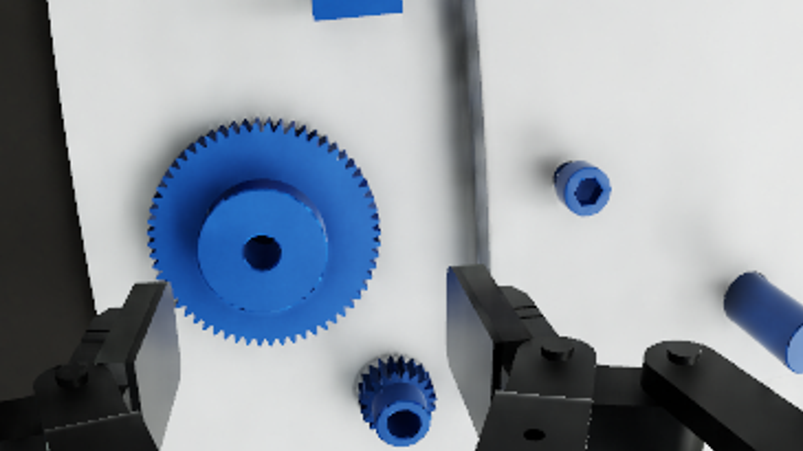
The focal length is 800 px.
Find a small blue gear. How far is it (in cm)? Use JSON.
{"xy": [392, 405], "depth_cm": 20.7}
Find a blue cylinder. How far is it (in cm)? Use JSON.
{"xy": [777, 328], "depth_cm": 18.2}
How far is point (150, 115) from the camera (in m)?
0.21
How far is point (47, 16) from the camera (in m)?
0.21
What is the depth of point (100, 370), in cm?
11.4
